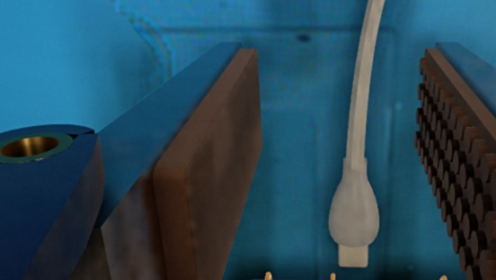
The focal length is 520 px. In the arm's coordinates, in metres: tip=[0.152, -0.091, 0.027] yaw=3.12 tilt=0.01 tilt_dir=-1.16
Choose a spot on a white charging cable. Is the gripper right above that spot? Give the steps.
White charging cable: pixel (364, 79)
Where the gripper would land: (336, 62)
Gap right in the image ≈ 0.007 m
Gap up in the image ≈ -0.003 m
Image right, in the arm's axes = (cos(yaw), sin(yaw)) = (cos(3.12), sin(3.12)) = (-1.000, 0.022)
Image up, in the arm's axes = (-sin(yaw), cos(yaw)) = (-0.022, -1.000)
Move = gap right × image right + gap up × image up = 0.007 × (-1.000, 0.022) + (-0.003) × (-0.022, -1.000) = (-0.007, 0.003) m
New position = tip + move = (0.152, -0.091) + (-0.007, 0.003) = (0.145, -0.088) m
Distance to move = √((-0.007)² + 0.003²) = 0.008 m
Lined up (within 0.02 m)? 0.008 < 0.02, so yes
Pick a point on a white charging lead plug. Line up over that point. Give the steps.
White charging lead plug: pixel (350, 221)
Where the gripper would land: (336, 62)
Gap right in the image ≈ 0.004 m
Gap up in the image ≈ -0.040 m
Image right, in the arm's axes = (cos(yaw), sin(yaw)) = (cos(3.12), sin(3.12)) = (-1.000, 0.022)
Image up, in the arm's axes = (-sin(yaw), cos(yaw)) = (-0.022, -1.000)
Move = gap right × image right + gap up × image up = 0.004 × (-1.000, 0.022) + (-0.040) × (-0.022, -1.000) = (-0.003, 0.040) m
New position = tip + move = (0.152, -0.091) + (-0.003, 0.040) = (0.149, -0.051) m
Distance to move = √((-0.003)² + 0.040²) = 0.040 m
Lined up before the move (within 0.02 m)? 0.040 ≥ 0.02, so no
